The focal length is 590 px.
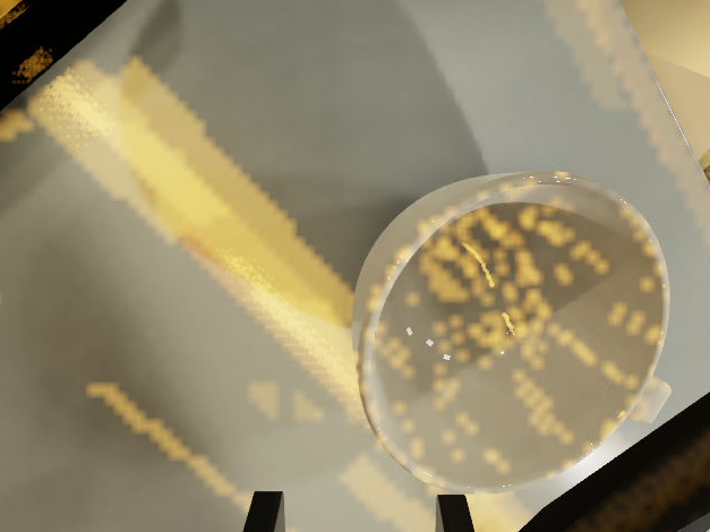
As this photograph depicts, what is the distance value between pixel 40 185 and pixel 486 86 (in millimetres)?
159

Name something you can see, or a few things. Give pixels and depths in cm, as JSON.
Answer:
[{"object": "cup", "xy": [454, 327], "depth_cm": 23.7}]

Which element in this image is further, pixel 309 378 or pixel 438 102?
pixel 309 378

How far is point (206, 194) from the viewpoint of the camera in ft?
0.667

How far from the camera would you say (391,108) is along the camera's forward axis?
8.31 inches

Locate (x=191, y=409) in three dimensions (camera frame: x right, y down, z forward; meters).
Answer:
(-0.062, 0.054, 0.226)

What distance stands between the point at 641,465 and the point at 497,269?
206mm

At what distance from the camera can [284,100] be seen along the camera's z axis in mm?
200

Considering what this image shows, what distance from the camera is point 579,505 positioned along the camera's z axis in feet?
0.107

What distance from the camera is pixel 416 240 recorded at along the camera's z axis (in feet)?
0.516

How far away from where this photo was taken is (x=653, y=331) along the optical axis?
0.193 meters

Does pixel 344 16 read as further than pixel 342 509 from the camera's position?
No

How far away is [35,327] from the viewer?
20.2 centimetres

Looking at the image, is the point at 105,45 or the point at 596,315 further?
the point at 596,315

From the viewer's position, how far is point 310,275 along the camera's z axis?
223 mm

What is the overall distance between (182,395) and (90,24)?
0.131 metres

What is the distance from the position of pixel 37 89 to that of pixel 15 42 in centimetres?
1.5

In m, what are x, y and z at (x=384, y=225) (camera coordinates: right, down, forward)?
(0.011, -0.016, 0.225)
